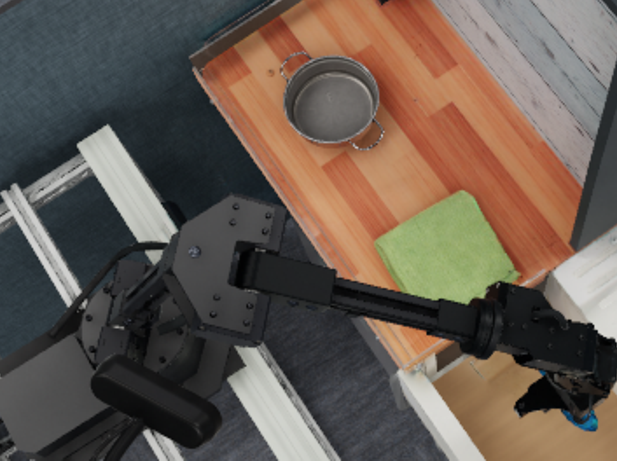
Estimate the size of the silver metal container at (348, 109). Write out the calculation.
True span ≈ 10.0 cm
Edge pixels: (283, 97), (379, 106)
Span in the image = √((379 − 283)² + (106 − 97)²) = 96 px
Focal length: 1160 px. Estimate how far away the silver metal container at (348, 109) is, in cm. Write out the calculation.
Depth = focal length × true span ÷ span in the image = 1160 × 10.0 ÷ 96 = 120.8 cm
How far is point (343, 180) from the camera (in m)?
1.19
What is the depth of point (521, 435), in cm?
120.6
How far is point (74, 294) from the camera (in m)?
1.18
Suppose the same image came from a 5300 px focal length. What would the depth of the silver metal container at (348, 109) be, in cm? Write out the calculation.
Depth = focal length × true span ÷ span in the image = 5300 × 10.0 ÷ 96 = 552.1 cm
